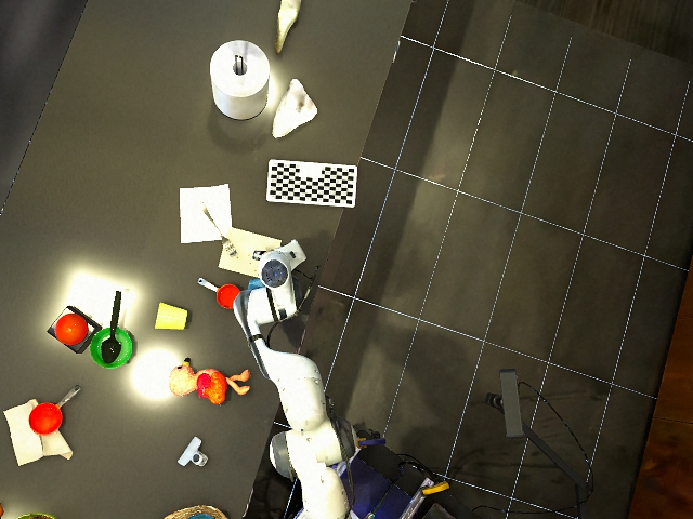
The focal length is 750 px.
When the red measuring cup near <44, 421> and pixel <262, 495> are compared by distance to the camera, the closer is the red measuring cup near <44, 421>.
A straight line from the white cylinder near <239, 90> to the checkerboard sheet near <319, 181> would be 0.38 meters long.
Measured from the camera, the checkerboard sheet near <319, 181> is 2.31 meters away.
